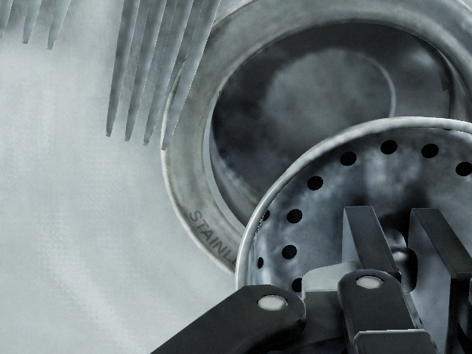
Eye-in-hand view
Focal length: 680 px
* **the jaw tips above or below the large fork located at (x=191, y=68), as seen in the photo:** below
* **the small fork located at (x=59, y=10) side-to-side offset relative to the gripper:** left: 0.082 metres
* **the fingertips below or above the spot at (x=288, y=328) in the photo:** above
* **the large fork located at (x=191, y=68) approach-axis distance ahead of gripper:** 0.031 metres
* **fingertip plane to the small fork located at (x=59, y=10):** 0.024 metres
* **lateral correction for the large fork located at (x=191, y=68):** left: 0.050 metres
